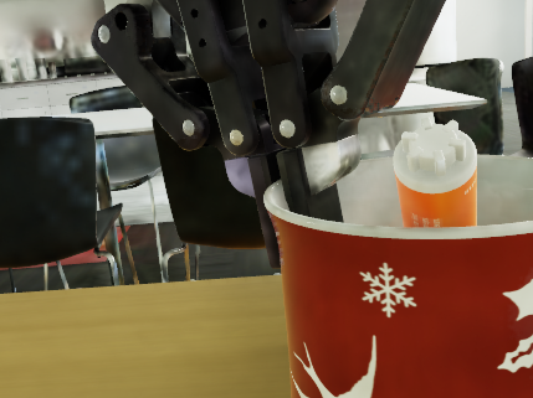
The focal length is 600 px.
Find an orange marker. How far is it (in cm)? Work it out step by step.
Location: (437, 197)
Edges: (434, 124), (434, 228)
Size in pixels = 228 - 124 = 104 px
True size ≈ 2.2 cm
Distance from the camera = focal length · true size / size in pixels = 600 · 2.2 / 104 = 12.7 cm
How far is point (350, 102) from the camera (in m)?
0.162
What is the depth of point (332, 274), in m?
0.144
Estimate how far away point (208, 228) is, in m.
1.472
